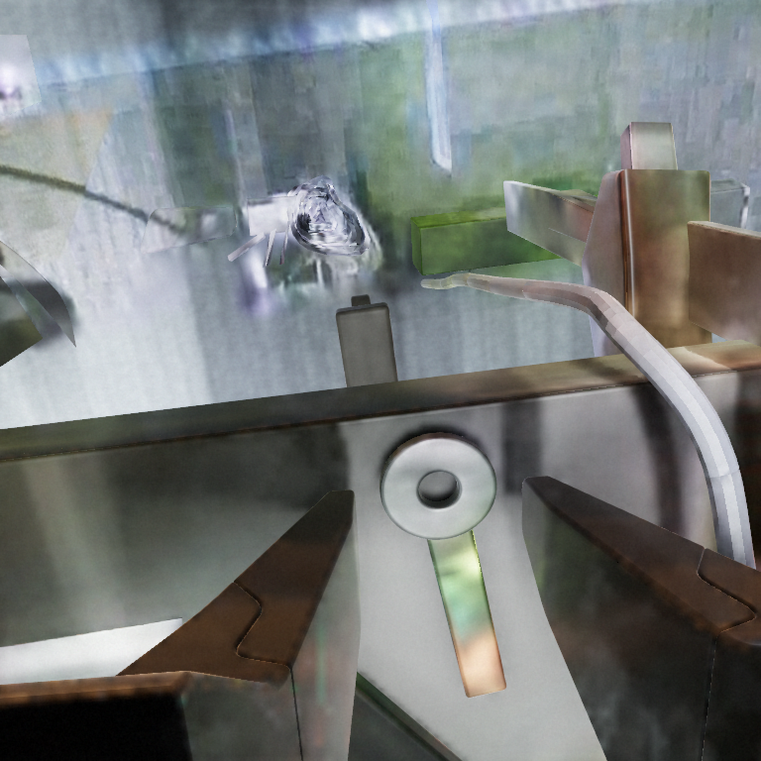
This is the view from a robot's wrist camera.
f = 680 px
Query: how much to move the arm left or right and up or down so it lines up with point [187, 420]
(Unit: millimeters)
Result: left by 43 millimeters / up by 11 millimeters
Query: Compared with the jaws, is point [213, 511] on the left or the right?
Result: left
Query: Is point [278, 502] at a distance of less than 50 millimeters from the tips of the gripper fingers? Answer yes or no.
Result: yes
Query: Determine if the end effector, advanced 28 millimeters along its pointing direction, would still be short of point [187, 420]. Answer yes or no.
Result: no
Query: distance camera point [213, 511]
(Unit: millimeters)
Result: 115 millimeters
